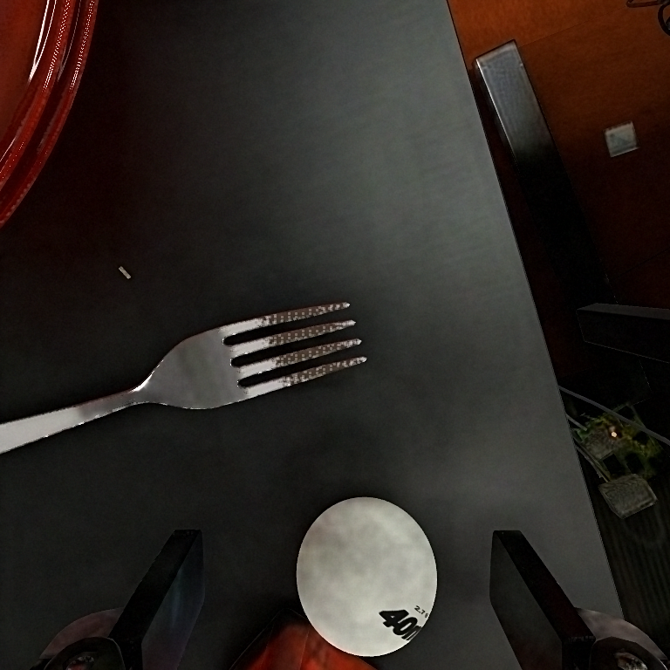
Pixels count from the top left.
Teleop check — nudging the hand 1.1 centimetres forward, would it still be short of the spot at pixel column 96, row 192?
Yes

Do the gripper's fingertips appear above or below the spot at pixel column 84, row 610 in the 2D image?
Above

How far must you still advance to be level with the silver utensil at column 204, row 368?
1.8 centimetres

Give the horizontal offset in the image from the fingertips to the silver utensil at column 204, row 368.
Left by 4.5 centimetres

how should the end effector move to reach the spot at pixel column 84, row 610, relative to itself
Left by 9.1 centimetres; down by 4.0 centimetres; forward by 2.0 centimetres

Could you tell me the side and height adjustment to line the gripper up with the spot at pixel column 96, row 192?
Left by 7.8 centimetres; up by 10.2 centimetres

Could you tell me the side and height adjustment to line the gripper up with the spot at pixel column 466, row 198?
Right by 3.6 centimetres; up by 10.0 centimetres

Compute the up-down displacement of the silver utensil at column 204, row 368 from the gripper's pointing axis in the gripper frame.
Up by 4.7 centimetres

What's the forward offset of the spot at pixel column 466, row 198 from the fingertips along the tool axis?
1.9 centimetres

